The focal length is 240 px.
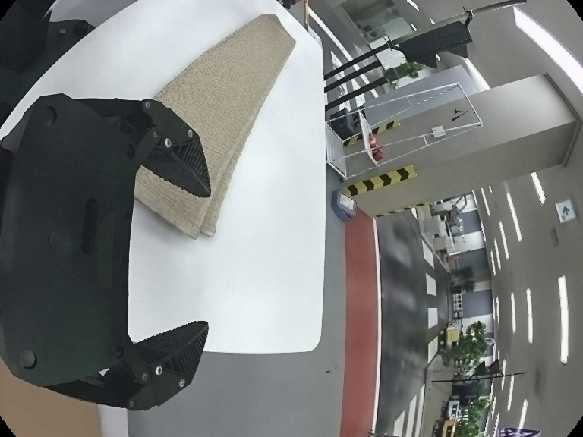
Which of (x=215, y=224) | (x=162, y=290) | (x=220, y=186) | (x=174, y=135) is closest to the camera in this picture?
(x=174, y=135)

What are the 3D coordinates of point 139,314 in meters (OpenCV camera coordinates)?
(-0.169, 0.107, 0.219)

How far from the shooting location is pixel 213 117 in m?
0.358

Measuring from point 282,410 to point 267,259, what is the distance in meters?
1.442

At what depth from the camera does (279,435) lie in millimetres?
1134

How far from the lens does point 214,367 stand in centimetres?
100.7

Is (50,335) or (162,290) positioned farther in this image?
(162,290)

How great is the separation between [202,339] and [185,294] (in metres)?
0.147

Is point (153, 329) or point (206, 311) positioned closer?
point (153, 329)

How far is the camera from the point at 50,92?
0.162 metres

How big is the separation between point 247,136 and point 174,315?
320 millimetres

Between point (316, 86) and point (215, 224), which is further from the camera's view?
point (316, 86)

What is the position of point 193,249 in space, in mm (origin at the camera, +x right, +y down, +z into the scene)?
(-127, 40, 296)

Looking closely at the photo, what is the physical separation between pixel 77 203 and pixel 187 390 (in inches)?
47.97

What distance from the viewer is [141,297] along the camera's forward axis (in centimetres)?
22.7

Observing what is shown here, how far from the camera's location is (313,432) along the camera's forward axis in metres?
1.350

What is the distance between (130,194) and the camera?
0.235 feet

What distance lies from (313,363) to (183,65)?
1.841 meters

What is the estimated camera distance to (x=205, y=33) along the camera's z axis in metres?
0.389

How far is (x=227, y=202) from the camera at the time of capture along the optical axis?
0.356 metres

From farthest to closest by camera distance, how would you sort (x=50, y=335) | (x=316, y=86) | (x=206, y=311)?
(x=316, y=86) → (x=206, y=311) → (x=50, y=335)

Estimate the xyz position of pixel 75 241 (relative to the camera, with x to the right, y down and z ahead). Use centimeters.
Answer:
(-6.0, 0.6, 4.8)

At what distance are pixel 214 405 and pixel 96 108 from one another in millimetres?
1344
